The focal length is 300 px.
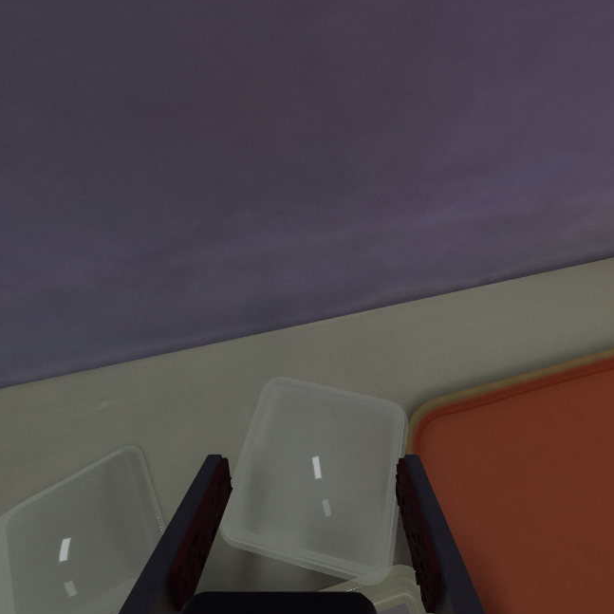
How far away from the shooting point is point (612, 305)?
7.69 inches

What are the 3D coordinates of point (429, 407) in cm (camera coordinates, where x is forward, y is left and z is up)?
(16.0, -7.3, -6.2)

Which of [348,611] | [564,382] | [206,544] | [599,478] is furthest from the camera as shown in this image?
[564,382]

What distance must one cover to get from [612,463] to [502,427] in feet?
0.193

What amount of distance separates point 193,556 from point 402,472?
69mm

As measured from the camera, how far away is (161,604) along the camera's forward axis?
0.068 metres

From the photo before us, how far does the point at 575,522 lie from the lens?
12.8 centimetres

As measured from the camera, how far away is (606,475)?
0.138 meters

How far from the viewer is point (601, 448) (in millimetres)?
145

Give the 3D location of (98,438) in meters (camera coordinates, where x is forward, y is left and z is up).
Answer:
(0.177, 0.118, -0.082)

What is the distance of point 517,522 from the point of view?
0.131 m

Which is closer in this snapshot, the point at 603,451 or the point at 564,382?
the point at 603,451

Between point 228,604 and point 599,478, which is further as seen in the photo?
point 599,478

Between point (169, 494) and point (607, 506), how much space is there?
23.0 cm

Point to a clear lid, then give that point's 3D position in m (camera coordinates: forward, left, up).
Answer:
(346, 480), at (0.094, -0.015, -0.061)

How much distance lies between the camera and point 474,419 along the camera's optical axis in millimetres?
159

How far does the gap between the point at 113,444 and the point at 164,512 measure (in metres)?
0.050

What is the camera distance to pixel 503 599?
4.58 inches
